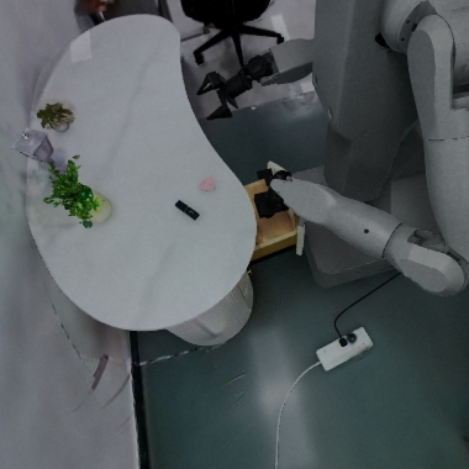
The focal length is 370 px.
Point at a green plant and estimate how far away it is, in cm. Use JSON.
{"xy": [93, 212], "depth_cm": 102.2}
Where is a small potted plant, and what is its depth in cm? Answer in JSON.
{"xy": [52, 117], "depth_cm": 118.0}
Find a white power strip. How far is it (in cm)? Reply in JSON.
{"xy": [331, 358], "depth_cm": 154.9}
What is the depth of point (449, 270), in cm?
74.3
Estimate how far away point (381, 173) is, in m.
1.199
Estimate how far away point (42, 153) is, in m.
1.009
